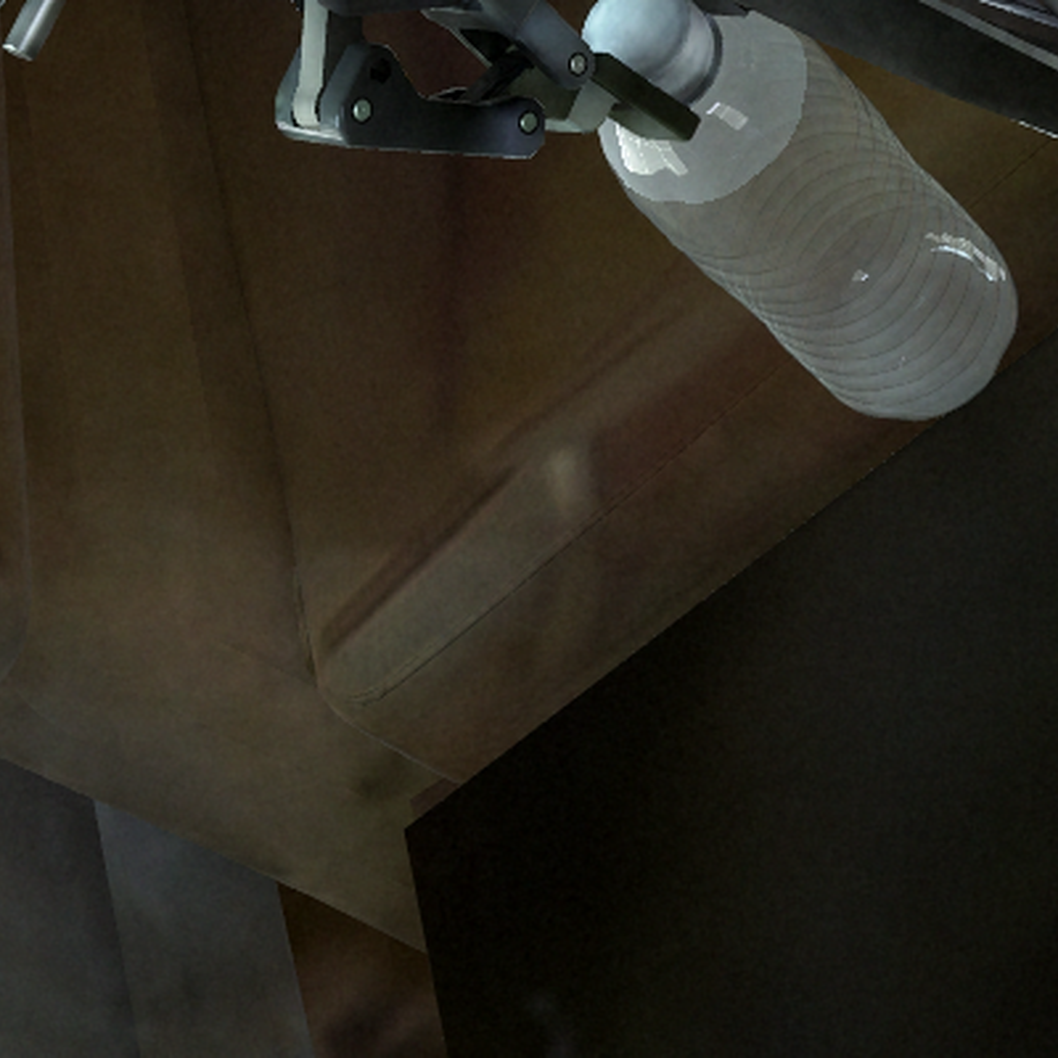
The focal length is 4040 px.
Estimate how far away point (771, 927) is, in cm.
155.9
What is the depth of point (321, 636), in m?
1.860
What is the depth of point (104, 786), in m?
1.926
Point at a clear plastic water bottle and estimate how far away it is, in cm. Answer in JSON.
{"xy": [747, 202], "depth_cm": 100.2}
